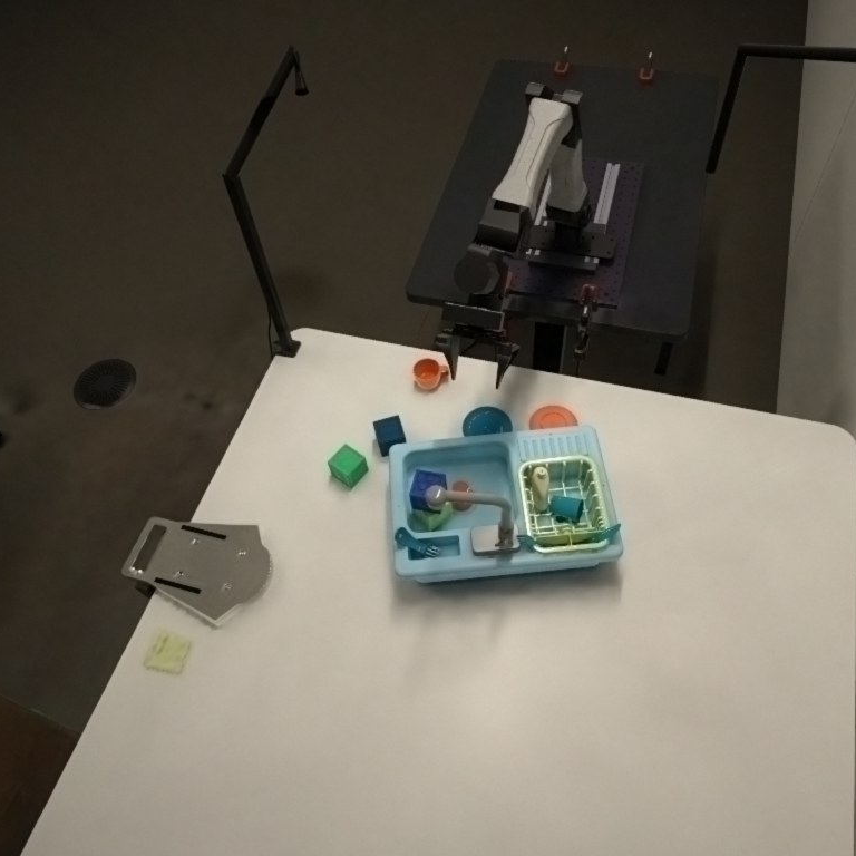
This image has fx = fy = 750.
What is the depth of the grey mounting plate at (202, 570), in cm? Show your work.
Physical size ≈ 16.8 cm
Opposite edges: (184, 606), (217, 522)
Size in pixels = sqrt((217 - 184)^2 + (606 - 522)^2) = 90 px
Distance from the camera = focal length * physical size / size in pixels = 750 * 16.8 / 90 = 140.0 cm
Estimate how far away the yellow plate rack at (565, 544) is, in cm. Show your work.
Physical size ≈ 14.1 cm
Opposite edges: (523, 511), (603, 498)
Size in pixels = sqrt((603 - 523)^2 + (511 - 498)^2) = 81 px
Distance from the camera = focal length * physical size / size in pixels = 750 * 14.1 / 81 = 130.6 cm
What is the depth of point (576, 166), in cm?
136.8
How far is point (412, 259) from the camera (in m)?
2.756
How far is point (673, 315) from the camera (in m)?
1.512
